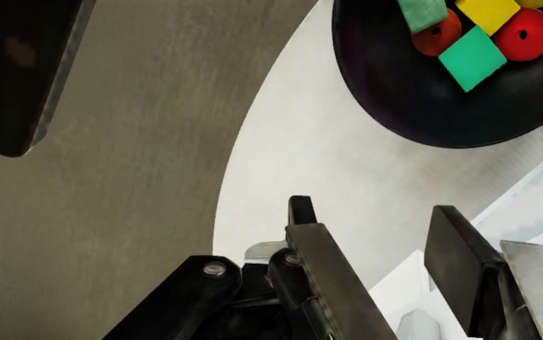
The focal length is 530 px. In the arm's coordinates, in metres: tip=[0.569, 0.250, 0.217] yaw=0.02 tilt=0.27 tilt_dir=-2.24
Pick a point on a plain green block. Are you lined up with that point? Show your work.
Plain green block: at (481, 59)
Where the gripper would land: (379, 16)
Gap right in the picture ≈ 0.074 m
Gap up in the picture ≈ -0.015 m
Picture right, in the arm's axes = (cos(yaw), sin(yaw)) = (cos(0.02), sin(0.02)) = (1.000, 0.020)
Picture up, in the arm's axes = (-sin(yaw), cos(yaw)) = (-0.020, 1.000)
Move = gap right × picture right + gap up × picture up = 0.074 × (1.000, 0.020) + (-0.015) × (-0.020, 1.000) = (0.074, -0.014) m
New position = tip + move = (0.569, 0.250) + (0.074, -0.014) = (0.643, 0.236) m
Length of the move = √(0.074² + (-0.014)²) = 0.075 m
Lined up (within 0.02 m)? 0.075 ≥ 0.02, so no
